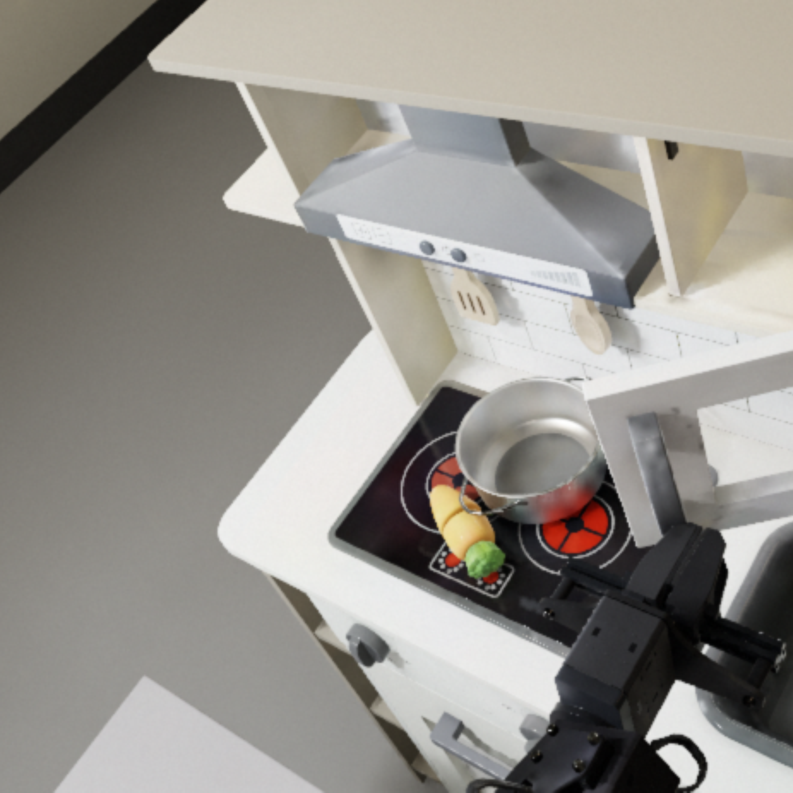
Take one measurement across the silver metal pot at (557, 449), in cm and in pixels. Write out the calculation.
Actual size: about 12.3 cm
Edges: (525, 378), (536, 524)
Size in the image = sqrt((536 - 525)^2 + (524 - 378)^2) = 146 px
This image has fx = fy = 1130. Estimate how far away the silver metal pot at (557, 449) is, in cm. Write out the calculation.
Depth = focal length * actual size / size in the image = 1130 * 12.3 / 146 = 95.2 cm
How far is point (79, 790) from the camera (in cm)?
101.5
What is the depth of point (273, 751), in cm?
146.7
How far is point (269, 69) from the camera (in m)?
0.747
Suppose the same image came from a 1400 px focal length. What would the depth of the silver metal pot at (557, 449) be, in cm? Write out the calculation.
Depth = focal length * actual size / size in the image = 1400 * 12.3 / 146 = 117.9 cm
